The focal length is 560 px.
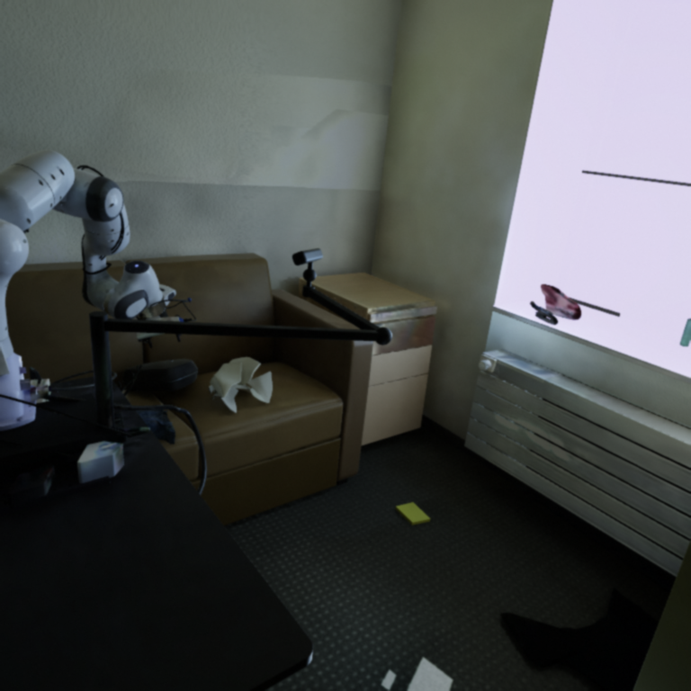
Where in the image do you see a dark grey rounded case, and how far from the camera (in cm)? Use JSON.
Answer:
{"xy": [187, 372], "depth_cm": 204.3}

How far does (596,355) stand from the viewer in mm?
2080

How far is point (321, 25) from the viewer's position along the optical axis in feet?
7.89

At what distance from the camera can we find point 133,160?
213.8 centimetres

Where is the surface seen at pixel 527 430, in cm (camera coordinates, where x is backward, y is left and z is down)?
(-220.4, -71.3, 33.3)

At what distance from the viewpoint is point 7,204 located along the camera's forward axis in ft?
3.63

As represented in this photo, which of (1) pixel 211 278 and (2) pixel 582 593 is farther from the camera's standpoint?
(1) pixel 211 278

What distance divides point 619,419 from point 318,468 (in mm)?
1099

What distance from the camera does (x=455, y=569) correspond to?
1.96m

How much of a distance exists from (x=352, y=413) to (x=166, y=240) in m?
1.04

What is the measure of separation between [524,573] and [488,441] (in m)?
0.56

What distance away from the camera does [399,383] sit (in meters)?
2.55

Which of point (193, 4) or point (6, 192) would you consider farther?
point (193, 4)

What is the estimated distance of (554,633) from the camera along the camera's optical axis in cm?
172.0

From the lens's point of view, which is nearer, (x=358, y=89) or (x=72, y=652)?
(x=72, y=652)

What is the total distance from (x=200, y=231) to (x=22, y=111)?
75.2 centimetres

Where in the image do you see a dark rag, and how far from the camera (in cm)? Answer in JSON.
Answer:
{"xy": [596, 645], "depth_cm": 169.7}

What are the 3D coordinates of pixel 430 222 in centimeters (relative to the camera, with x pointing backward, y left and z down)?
(-264.8, -40.0, -57.7)

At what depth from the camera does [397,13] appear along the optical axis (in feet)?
8.55
